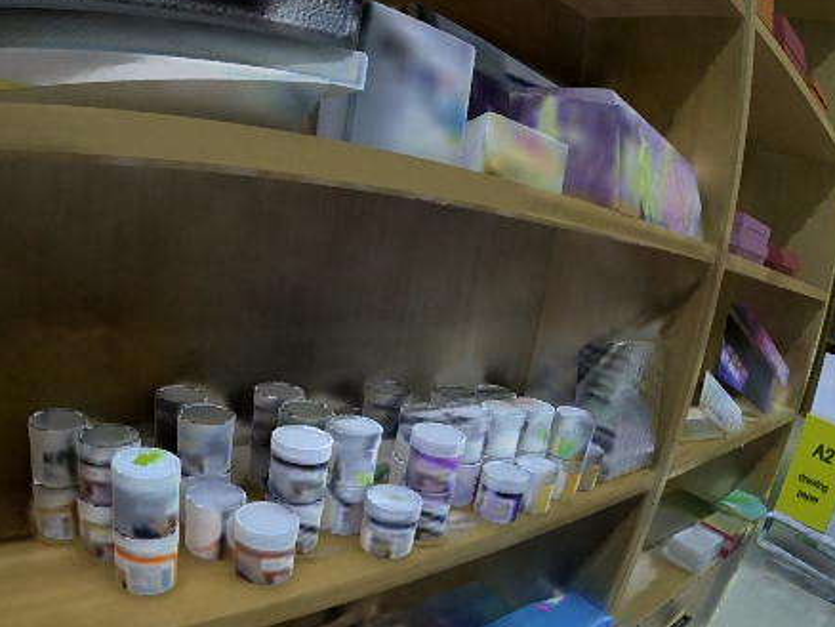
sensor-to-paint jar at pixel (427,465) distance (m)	0.572
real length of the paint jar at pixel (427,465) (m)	0.071
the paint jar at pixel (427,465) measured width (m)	0.049
